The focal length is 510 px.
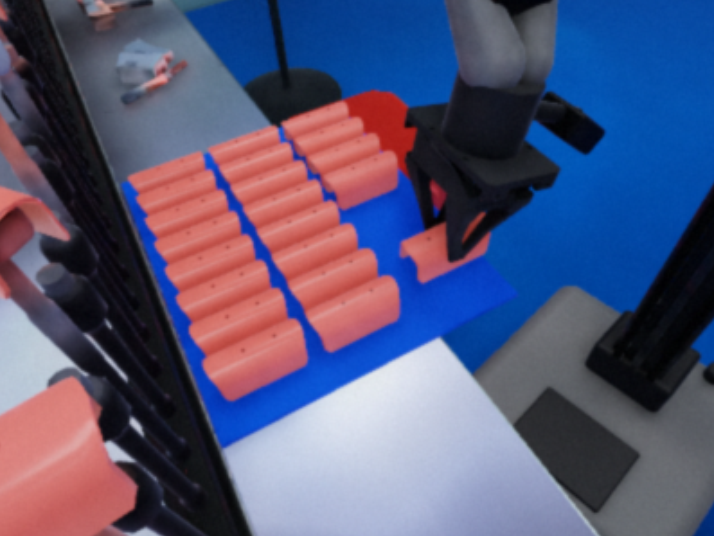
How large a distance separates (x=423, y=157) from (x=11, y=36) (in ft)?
1.344

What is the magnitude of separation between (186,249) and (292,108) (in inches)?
67.70

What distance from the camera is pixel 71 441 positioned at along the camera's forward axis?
11.7cm

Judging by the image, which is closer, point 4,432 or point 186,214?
point 4,432

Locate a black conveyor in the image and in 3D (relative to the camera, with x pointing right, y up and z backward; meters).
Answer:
(20,44), at (-0.316, 0.210, -0.493)

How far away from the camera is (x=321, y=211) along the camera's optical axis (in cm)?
46.8

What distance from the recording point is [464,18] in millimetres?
296

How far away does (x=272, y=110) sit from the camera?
2.062 m

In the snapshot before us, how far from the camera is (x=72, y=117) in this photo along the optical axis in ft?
2.214

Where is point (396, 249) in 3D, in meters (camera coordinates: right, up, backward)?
(0.037, 0.017, -0.475)

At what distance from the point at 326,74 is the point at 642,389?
5.904 feet

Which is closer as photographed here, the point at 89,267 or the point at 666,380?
the point at 89,267

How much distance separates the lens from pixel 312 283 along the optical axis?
414mm

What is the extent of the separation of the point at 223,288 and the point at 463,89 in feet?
0.778

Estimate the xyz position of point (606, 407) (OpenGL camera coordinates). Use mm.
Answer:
(498, -278, -994)

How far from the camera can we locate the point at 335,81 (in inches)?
86.52

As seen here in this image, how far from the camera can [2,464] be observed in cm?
11.3

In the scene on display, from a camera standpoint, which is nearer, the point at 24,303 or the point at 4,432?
the point at 4,432
